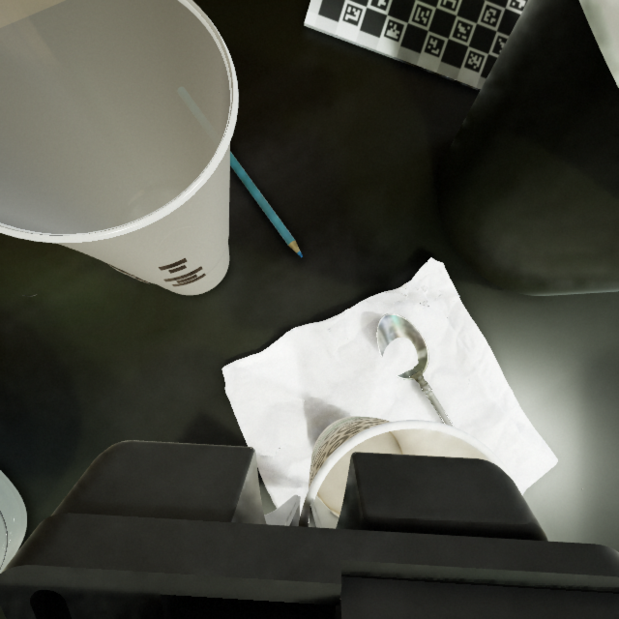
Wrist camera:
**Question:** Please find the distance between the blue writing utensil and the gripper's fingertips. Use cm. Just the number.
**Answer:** 21.3

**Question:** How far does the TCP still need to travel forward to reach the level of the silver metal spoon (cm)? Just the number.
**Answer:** 14.5

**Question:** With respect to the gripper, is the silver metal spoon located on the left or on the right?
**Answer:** right

